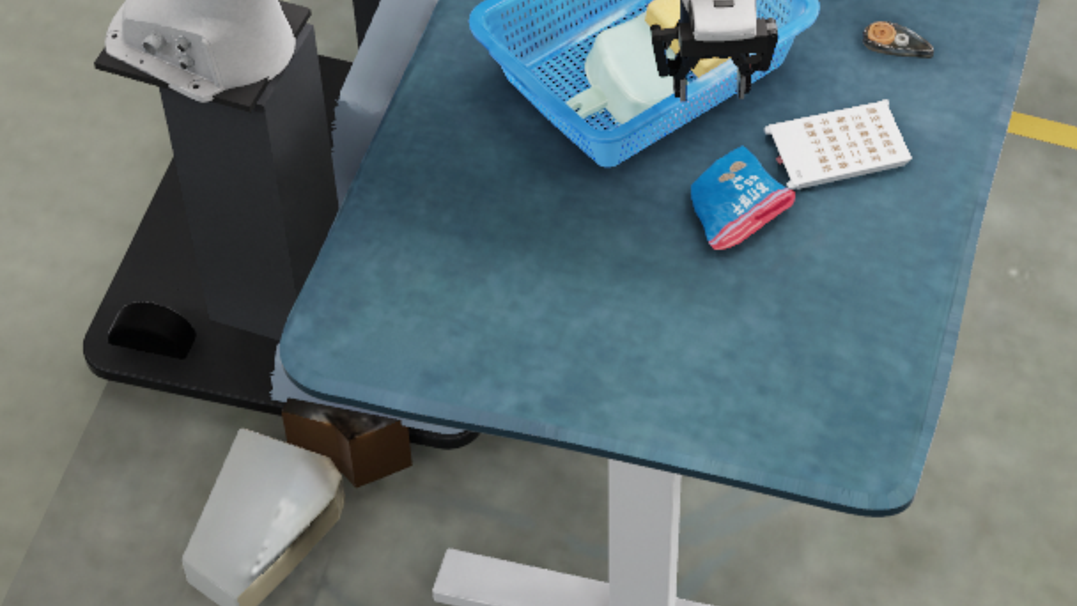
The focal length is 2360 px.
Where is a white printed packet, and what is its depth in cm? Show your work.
Pixel: (831, 144)
Endpoints: (776, 158), (899, 131)
Apparent size = sqrt((899 - 776)^2 + (158 - 131)^2) = 126 px
Actual size ≈ 14.9 cm
Distance = focal length * actual size / apparent size = 2360 * 14.9 / 126 = 279.1 cm
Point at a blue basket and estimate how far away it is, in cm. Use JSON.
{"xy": [652, 124], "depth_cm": 267.9}
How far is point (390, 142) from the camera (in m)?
2.735
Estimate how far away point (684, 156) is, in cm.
273.2
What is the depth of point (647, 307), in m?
2.593
